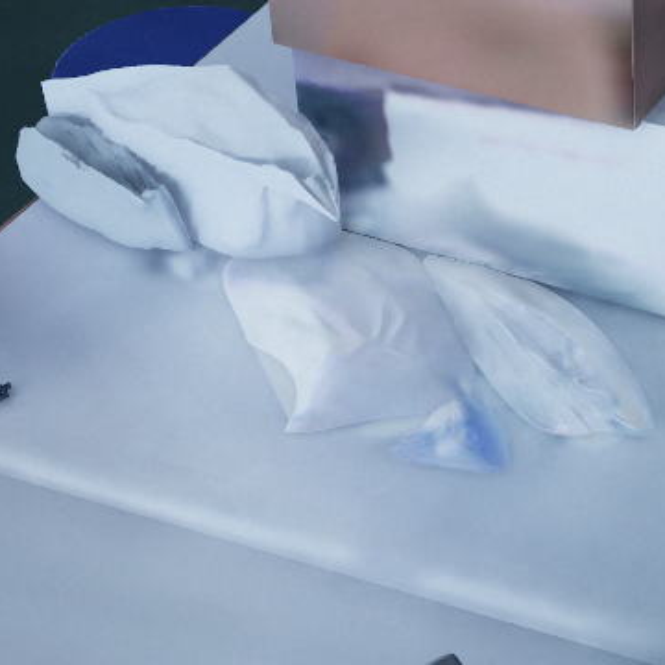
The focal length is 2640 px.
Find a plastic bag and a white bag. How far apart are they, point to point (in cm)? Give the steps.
Plastic bag: at (331, 318), depth ≈ 210.9 cm
White bag: at (265, 154), depth ≈ 210.4 cm
Gap across the image ≈ 14.1 cm
Depth gap = 210.9 - 210.4 = 0.5 cm
Total distance = √(gap across the image² + depth gap²) = √(14.1² + 0.5²) = 14.1 cm
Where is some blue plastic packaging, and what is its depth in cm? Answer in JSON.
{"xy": [470, 442], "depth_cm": 200.3}
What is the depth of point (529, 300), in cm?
216.0
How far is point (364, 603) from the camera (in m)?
1.871
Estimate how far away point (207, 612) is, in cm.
187.0
